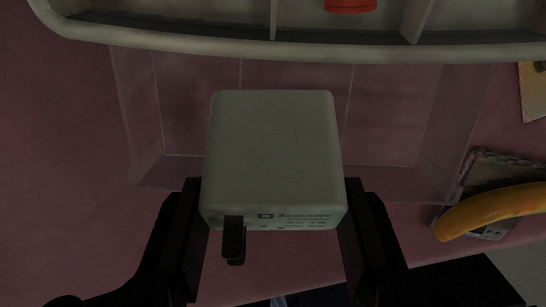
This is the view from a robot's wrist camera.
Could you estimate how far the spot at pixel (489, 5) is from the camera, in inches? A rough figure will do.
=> 5 inches
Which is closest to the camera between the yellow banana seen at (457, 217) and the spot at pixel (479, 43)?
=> the spot at pixel (479, 43)
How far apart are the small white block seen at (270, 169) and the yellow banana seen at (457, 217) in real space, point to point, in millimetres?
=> 355 millimetres
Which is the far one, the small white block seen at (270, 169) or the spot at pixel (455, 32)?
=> the spot at pixel (455, 32)
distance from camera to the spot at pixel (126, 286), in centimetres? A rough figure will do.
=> 7 centimetres
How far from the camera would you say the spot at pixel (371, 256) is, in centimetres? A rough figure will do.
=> 8 centimetres
